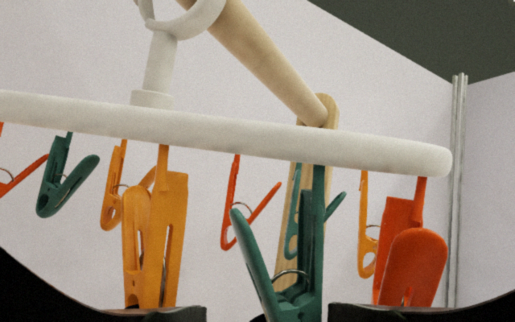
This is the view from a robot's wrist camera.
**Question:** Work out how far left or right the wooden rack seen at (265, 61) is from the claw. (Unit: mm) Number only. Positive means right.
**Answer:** 4

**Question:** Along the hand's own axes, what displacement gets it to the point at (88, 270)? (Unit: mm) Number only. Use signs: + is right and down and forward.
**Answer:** -249, 216, 296

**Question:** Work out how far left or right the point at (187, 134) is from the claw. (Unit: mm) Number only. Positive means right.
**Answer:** -26

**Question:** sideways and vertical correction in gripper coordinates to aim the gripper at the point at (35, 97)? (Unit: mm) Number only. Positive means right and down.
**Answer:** -82, -60

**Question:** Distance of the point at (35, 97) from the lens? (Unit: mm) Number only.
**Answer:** 110

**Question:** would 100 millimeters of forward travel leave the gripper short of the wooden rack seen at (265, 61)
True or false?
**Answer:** True

